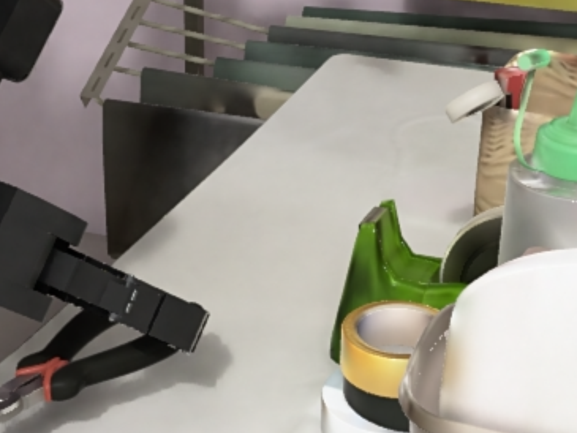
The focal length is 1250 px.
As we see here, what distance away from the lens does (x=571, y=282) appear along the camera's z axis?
1.575 ft

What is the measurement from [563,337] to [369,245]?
0.907 ft

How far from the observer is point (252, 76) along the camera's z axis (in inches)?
76.34

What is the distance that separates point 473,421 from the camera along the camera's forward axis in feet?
1.74

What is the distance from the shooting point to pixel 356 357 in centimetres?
68.4

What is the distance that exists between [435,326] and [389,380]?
0.09 m

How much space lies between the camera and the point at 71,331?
72.7cm

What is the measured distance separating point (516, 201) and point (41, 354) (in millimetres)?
276

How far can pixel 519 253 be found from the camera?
0.63m

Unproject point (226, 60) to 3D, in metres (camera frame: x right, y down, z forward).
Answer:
(-0.095, -0.241, 1.955)

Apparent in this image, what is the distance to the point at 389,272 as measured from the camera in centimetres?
76.8

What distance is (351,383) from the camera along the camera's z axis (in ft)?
2.28

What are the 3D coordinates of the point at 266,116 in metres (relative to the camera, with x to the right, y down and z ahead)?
(-0.033, -0.152, 1.901)

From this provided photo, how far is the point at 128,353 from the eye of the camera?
70.8cm

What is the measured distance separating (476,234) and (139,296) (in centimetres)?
21.4

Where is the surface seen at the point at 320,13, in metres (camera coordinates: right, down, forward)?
(0.052, -0.332, 2.055)
